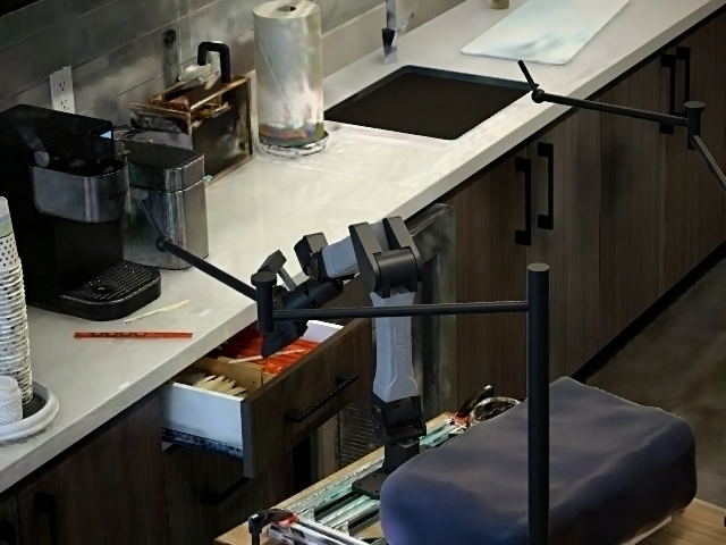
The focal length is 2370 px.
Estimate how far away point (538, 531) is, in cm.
352.1
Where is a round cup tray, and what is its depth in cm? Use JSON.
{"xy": [32, 422], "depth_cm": 405.5}
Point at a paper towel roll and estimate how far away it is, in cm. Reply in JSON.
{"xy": [287, 67], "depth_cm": 524.2}
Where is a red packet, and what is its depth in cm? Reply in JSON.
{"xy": [81, 335], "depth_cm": 443.9}
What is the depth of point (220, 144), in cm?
519.7
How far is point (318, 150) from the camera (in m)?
5.34
